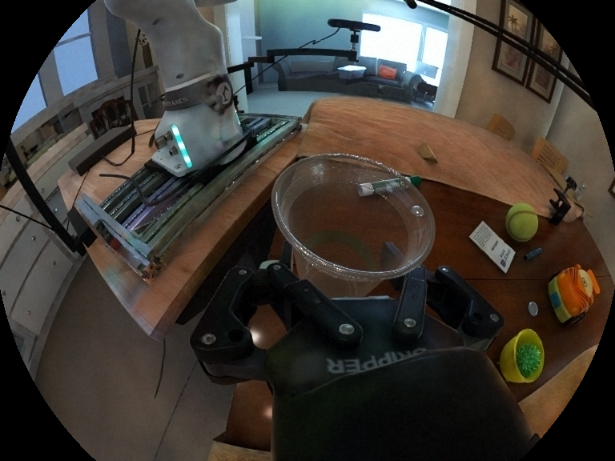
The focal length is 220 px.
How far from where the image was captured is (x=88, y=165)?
50.2 cm

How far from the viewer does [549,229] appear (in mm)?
267

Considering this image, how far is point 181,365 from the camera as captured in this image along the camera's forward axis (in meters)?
0.719

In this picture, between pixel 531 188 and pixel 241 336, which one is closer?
pixel 241 336

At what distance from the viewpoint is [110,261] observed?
0.252 metres

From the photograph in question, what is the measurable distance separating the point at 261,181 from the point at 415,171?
280 millimetres

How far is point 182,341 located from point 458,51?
2.536 m

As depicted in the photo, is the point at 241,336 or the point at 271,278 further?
the point at 271,278

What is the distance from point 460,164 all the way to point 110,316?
5.525ft

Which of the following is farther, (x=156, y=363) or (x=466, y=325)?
(x=156, y=363)

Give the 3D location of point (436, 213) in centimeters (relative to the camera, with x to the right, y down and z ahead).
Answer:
(19.3, -2.6, 28.3)

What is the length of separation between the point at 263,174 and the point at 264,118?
0.733ft

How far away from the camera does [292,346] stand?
69mm

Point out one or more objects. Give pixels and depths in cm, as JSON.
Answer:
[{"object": "black clamp", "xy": [549, 220], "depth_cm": 27.8}, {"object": "tennis ball", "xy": [524, 219], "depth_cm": 20.9}, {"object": "clear cup", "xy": [343, 202], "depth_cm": 16.7}, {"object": "white paper packet", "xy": [499, 257], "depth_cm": 22.0}, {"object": "small yellow bowl", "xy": [506, 369], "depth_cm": 11.4}]

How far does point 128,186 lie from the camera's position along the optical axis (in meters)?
0.329

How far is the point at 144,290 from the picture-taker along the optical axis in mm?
226

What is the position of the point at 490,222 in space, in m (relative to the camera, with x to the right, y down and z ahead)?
(0.312, -0.014, 0.274)

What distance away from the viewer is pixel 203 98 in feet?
0.821
